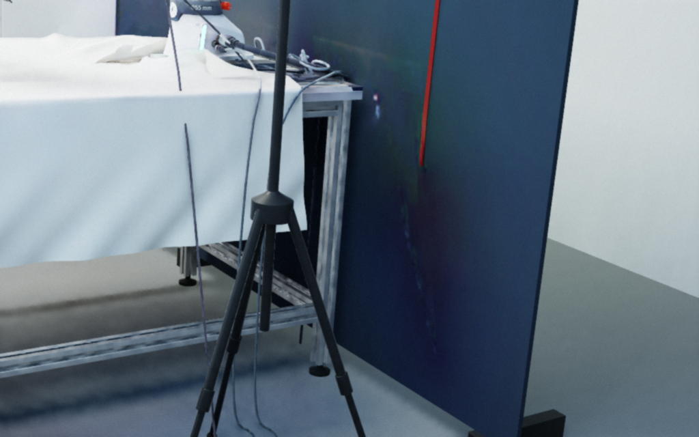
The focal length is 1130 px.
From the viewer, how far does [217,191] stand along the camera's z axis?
8.352ft

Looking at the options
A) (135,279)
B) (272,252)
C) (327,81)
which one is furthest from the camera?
(135,279)

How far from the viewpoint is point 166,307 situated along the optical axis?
10.794 ft

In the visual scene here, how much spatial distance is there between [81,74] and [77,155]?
31.9 centimetres

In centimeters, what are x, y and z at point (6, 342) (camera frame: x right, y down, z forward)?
(-89.5, 32.3, 295.7)

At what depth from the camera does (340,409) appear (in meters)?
2.731

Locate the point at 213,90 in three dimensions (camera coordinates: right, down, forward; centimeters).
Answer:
(-30.2, -28.4, 251.2)

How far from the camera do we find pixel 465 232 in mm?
2508

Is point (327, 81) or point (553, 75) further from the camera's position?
point (327, 81)

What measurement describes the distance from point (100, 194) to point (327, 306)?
0.733m

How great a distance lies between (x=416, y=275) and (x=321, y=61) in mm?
587

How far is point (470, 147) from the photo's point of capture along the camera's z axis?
246.7 centimetres

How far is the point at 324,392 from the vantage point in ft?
9.243

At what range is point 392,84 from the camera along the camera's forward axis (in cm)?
267.3

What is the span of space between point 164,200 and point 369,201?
55.5 cm

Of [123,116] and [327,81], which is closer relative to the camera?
[123,116]

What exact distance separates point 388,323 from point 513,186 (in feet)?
1.895

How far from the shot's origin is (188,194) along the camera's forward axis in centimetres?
250.0

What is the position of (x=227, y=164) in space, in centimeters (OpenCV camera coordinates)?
(-27.4, -12.0, 254.7)

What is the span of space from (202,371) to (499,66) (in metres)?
1.110

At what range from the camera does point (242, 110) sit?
8.335 feet

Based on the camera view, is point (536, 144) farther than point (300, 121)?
No

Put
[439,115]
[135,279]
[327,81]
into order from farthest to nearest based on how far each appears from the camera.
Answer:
[135,279] > [327,81] > [439,115]
